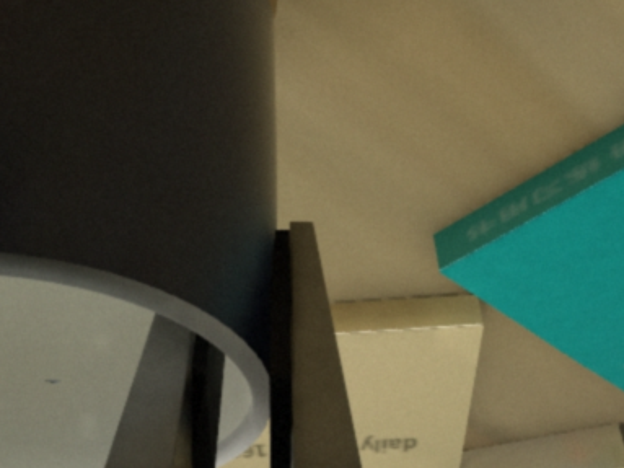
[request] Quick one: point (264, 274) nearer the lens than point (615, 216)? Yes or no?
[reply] Yes
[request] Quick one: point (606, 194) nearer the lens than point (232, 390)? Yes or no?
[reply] No
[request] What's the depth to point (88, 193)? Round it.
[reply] The distance between the lens and point (88, 193) is 12 centimeters.
